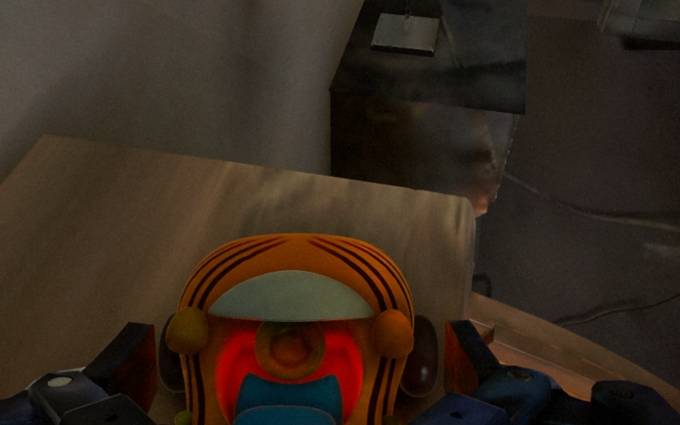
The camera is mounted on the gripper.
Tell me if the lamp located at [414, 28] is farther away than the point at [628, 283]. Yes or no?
no
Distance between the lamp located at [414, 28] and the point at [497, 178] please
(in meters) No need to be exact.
0.39 meters
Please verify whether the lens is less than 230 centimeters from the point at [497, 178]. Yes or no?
yes
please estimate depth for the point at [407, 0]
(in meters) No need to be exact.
1.26 meters
